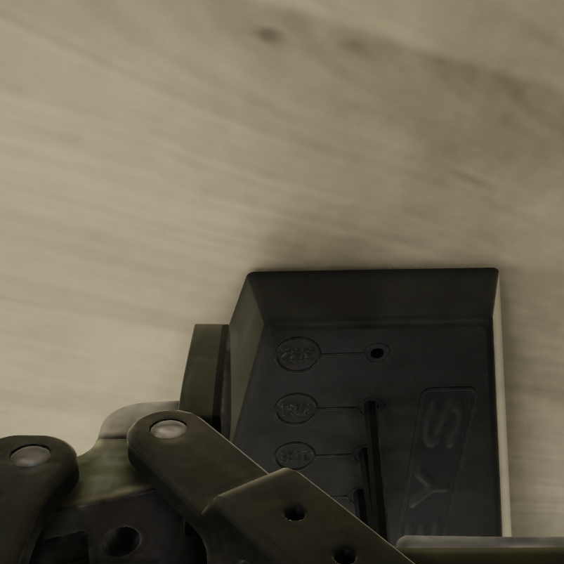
For the fingers to point straight at the surface at (162, 260), how much horizontal and vertical travel is needed?
=> left 2 inches, up 1 inch
Say how far the tool tip is from the surface at (302, 392).
=> around 1 inch
